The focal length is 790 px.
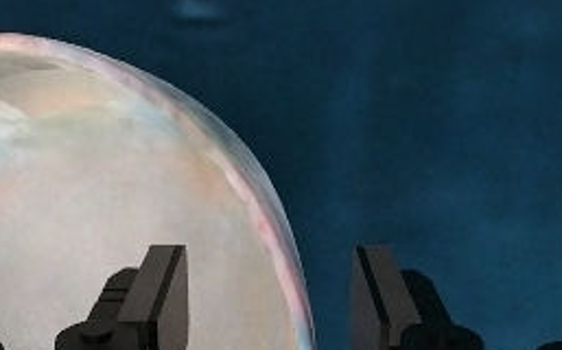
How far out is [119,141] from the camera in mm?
184

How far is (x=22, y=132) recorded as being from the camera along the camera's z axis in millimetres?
185

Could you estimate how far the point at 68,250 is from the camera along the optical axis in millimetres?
198

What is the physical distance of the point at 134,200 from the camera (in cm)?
19.0

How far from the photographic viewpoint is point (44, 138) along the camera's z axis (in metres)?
0.187

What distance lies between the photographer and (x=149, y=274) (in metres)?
0.140

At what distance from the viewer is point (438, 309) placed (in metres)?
0.136

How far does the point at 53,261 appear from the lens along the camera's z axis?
19.9 cm

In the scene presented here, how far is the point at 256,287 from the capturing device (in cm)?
17.4
